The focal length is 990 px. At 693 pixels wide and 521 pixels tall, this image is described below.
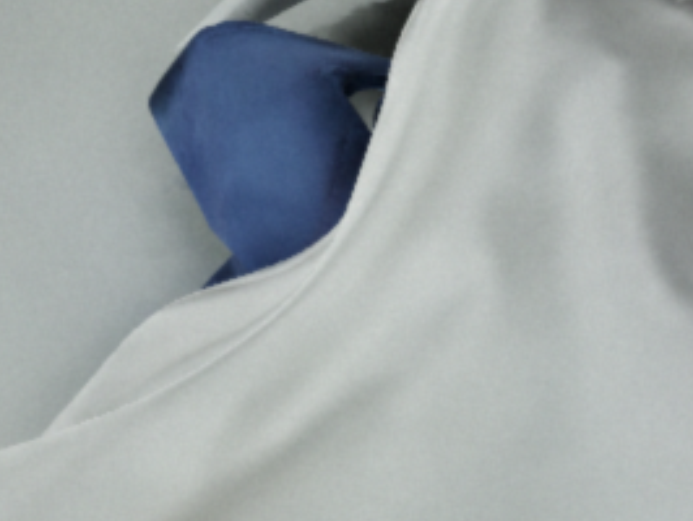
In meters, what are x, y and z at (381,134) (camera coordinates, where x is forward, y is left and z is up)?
(0.108, -0.004, 0.014)

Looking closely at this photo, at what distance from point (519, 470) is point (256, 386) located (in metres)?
0.023

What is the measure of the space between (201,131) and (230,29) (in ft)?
0.060

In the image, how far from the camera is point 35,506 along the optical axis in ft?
0.237

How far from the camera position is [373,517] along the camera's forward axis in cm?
6.0

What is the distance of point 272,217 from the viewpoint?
0.152 metres

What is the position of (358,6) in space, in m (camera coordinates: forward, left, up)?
(0.235, -0.003, 0.061)

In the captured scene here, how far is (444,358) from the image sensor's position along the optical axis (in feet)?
0.229

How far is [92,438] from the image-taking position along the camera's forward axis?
0.079 metres

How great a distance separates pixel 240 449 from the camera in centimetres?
6.9

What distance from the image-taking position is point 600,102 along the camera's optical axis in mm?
83

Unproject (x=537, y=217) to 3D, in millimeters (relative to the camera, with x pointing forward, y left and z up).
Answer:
(77, -15, 3)

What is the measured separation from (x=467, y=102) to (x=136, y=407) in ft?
0.132

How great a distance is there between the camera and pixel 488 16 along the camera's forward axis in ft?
0.327

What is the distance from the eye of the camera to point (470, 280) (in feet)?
0.246

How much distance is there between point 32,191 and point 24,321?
3.0 centimetres
